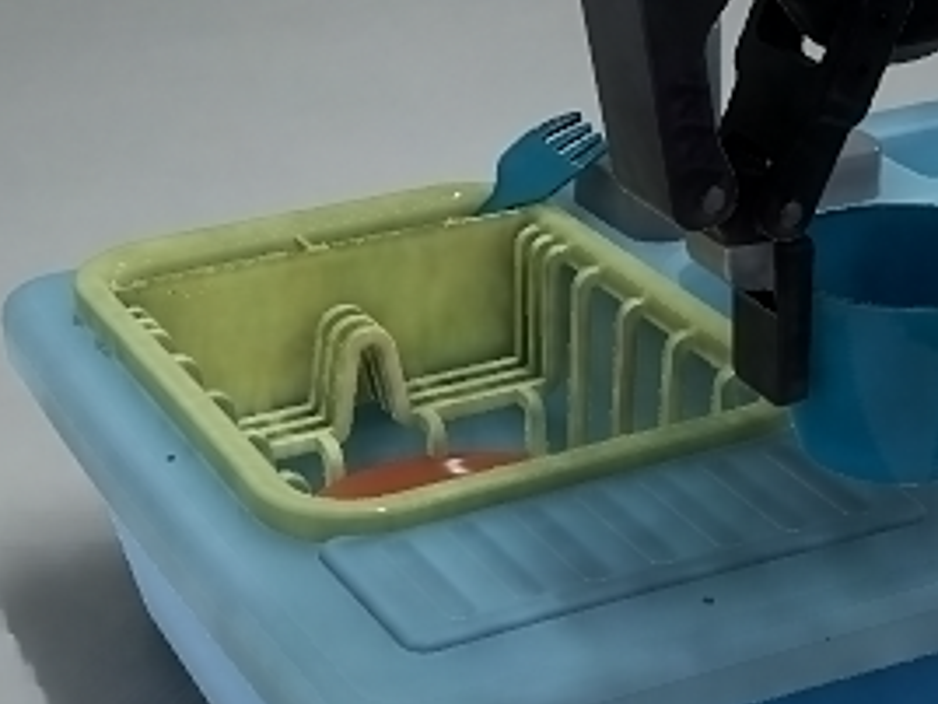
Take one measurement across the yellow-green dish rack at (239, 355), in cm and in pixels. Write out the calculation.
Physical size ≈ 14.3 cm
Edge pixels: (158, 406), (703, 303)
Size in pixels = sqrt((703 - 158)^2 + (406 - 303)^2) = 555 px
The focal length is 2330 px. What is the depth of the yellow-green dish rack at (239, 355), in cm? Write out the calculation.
Distance = focal length * physical size / size in pixels = 2330 * 14.3 / 555 = 60.0 cm
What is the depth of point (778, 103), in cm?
44.8
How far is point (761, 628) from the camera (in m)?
0.476
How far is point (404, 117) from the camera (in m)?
1.060
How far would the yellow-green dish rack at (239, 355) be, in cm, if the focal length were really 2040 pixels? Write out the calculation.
Distance = focal length * physical size / size in pixels = 2040 * 14.3 / 555 = 52.6 cm
